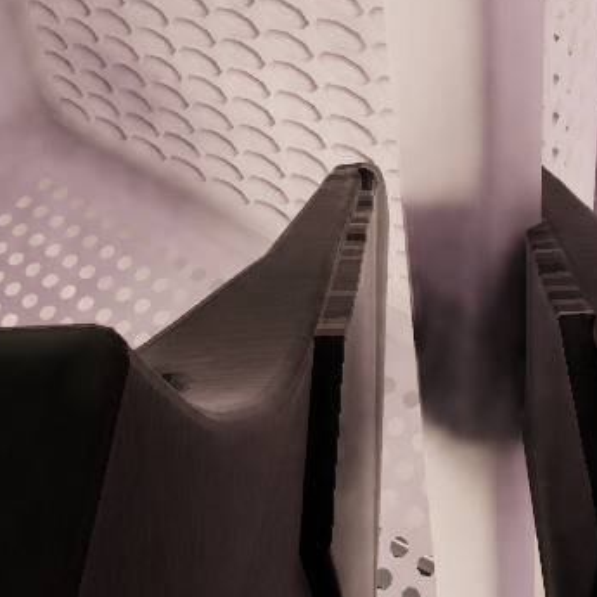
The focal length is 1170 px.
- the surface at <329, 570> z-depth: 85 mm
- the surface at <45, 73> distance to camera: 362 mm
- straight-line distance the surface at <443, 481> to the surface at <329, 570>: 65 mm
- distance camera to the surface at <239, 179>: 320 mm
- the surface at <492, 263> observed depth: 115 mm
